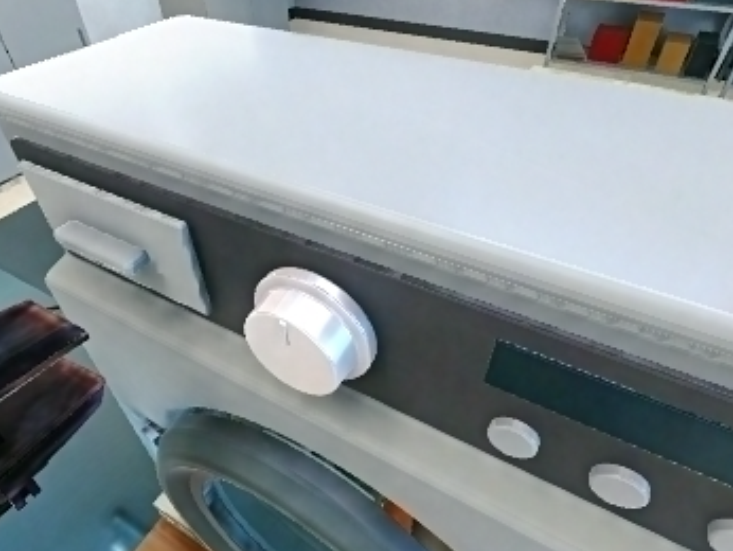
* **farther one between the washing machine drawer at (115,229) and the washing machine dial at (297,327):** The washing machine drawer
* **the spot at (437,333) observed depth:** 14.8 centimeters
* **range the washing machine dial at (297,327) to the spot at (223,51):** 16.1 centimeters
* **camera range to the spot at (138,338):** 23.6 centimeters
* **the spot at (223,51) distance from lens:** 23.2 centimeters
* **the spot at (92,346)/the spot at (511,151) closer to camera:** The spot at (511,151)
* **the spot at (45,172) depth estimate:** 20.1 centimeters
